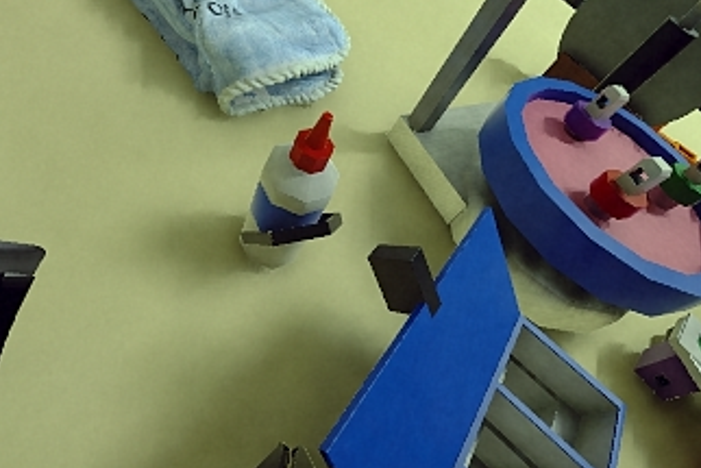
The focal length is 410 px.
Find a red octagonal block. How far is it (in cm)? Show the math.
Location: (621, 201)
Endpoints: (617, 169), (642, 210)
Size in pixels = sqrt((642 - 617)^2 + (210 - 169)^2) = 48 px
True size ≈ 2.5 cm
Depth = focal length * true size / size in pixels = 410 * 2.5 / 48 = 21.4 cm
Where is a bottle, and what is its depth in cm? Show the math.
Location: (310, 183)
Endpoints: (259, 177), (328, 200)
Size in pixels = sqrt((328 - 259)^2 + (200 - 177)^2) = 73 px
True size ≈ 3.2 cm
Depth = focal length * true size / size in pixels = 410 * 3.2 / 73 = 18.0 cm
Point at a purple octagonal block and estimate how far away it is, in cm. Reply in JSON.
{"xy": [595, 120], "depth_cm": 25.6}
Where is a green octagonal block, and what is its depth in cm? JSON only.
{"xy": [673, 190], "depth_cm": 24.2}
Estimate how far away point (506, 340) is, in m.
0.180
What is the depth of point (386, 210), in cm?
27.3
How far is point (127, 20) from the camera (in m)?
0.296
